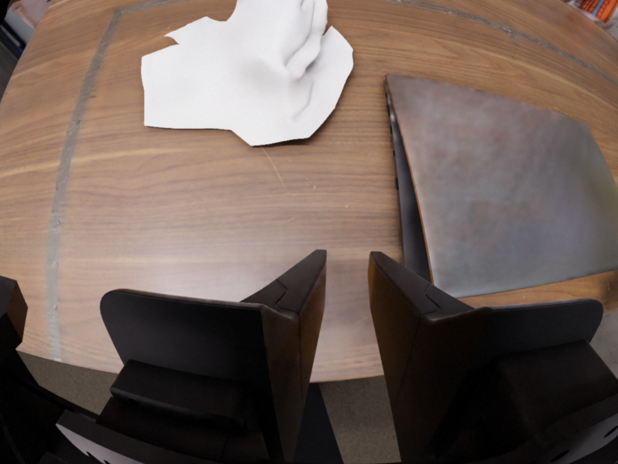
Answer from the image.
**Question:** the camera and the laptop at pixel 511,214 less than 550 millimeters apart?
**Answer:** Yep.

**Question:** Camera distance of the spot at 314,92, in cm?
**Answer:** 26.5

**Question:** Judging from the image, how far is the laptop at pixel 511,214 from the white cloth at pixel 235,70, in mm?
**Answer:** 282

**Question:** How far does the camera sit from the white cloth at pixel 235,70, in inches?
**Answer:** 9.6

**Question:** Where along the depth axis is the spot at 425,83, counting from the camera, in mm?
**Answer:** 275

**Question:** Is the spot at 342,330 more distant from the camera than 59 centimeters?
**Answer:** Nope.

